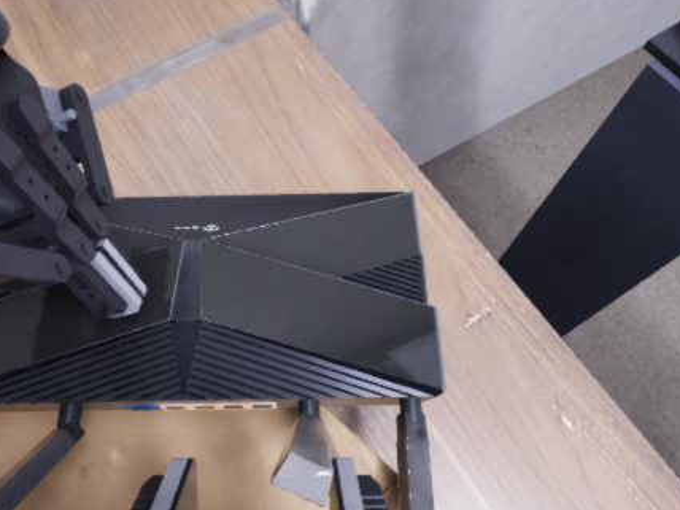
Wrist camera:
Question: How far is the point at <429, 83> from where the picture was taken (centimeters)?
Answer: 118.6 cm

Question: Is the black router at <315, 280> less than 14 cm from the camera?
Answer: no

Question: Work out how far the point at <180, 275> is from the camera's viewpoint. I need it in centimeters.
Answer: 29.5 cm

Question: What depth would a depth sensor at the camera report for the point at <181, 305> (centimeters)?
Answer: 28.5 cm

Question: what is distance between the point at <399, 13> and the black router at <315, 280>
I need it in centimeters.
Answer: 78.1 cm

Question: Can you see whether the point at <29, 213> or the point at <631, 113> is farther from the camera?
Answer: the point at <631, 113>

